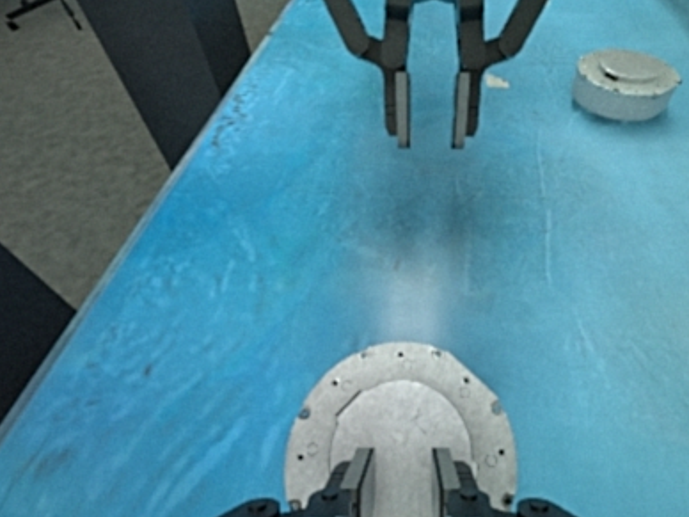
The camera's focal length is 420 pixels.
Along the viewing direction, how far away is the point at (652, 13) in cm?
Around 53.0 cm.
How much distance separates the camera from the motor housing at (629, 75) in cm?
Around 34.8 cm.
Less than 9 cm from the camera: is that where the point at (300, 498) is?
No.
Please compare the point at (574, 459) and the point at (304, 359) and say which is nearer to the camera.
The point at (574, 459).
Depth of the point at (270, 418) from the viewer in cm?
Around 24.3 cm.
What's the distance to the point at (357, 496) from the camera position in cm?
Around 12.7 cm.
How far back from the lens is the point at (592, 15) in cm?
Around 54.1 cm.
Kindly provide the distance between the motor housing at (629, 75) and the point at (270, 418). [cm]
Around 41.7 cm.
